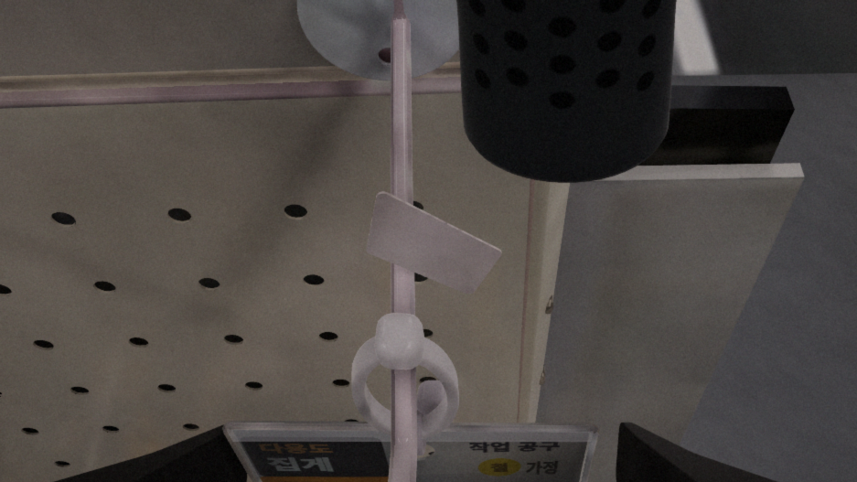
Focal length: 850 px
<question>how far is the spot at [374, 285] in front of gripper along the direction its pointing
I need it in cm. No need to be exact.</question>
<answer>About 6 cm</answer>
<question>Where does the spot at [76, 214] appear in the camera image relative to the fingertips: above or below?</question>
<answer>Above</answer>
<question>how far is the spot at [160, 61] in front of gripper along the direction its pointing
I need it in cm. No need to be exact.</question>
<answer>About 2 cm</answer>
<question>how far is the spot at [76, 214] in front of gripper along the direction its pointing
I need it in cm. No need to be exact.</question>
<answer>About 4 cm</answer>
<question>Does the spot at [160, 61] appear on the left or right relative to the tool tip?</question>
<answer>Left</answer>
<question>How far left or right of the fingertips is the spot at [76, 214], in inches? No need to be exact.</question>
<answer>Left by 4 in</answer>
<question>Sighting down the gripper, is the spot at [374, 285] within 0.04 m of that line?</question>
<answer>Yes</answer>
